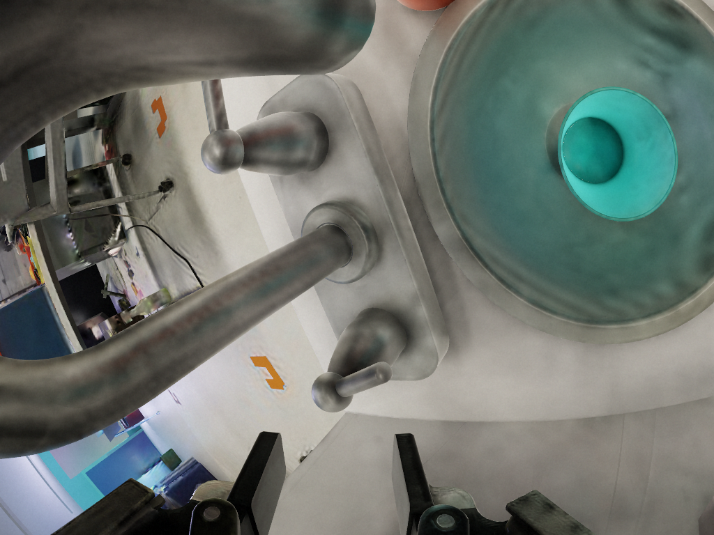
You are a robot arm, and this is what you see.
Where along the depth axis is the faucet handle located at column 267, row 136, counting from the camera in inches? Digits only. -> 4.3
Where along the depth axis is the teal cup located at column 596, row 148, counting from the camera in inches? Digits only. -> 5.1
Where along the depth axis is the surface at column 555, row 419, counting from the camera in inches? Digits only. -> 5.4
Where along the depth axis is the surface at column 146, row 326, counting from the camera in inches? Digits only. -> 2.7
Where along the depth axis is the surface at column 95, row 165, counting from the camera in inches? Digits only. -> 42.1
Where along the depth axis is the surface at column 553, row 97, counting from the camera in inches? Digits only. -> 5.2
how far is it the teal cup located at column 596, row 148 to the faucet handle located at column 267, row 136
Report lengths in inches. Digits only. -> 6.4
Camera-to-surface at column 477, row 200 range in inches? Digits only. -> 5.7
